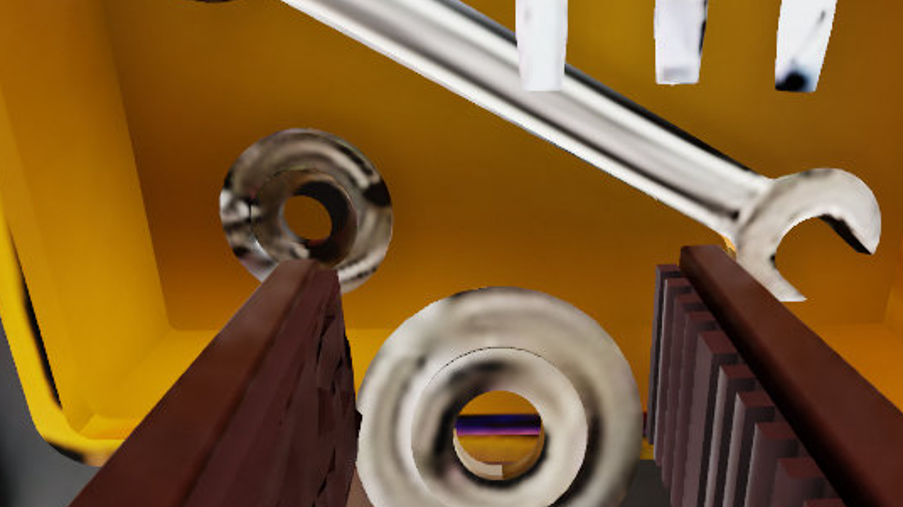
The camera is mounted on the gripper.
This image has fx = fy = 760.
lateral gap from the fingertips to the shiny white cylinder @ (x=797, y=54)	right: 5.0 centimetres
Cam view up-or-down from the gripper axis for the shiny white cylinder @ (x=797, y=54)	up
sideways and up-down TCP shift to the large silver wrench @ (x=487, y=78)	left: 0.1 centimetres and up: 2.1 centimetres
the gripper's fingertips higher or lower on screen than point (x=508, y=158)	lower
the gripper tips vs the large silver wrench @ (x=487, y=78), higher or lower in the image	lower
